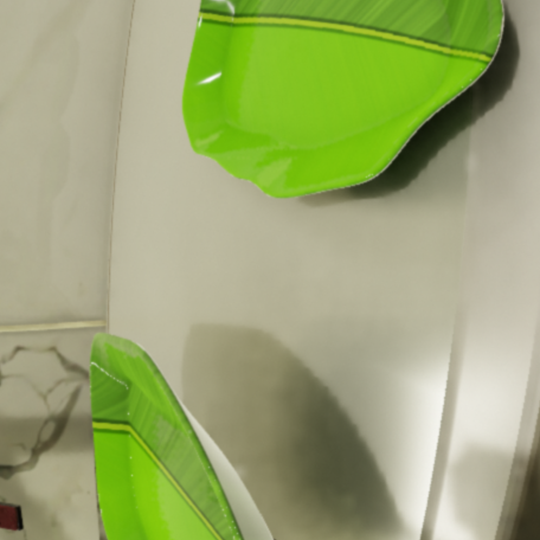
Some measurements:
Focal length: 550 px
<question>Need to know the nearer one: point (x=307, y=471) or point (x=217, y=290).</question>
<answer>point (x=307, y=471)</answer>
<question>How much distance separates the camera from point (x=23, y=439)? Write numbers in words.</question>
<answer>sixty-five centimetres</answer>
<question>Q: distance between point (x=23, y=439) and point (x=206, y=326)? Write numbers in words.</question>
<answer>forty-four centimetres</answer>
<question>Compared with point (x=206, y=326), is point (x=21, y=335) farther from the camera?</question>
<answer>yes</answer>
<question>Give me the depth of point (x=299, y=371). Write numbers in words.</question>
<answer>twenty-five centimetres</answer>
<question>depth from camera for point (x=347, y=528)
Write numbers in words.</question>
<answer>twenty-one centimetres</answer>
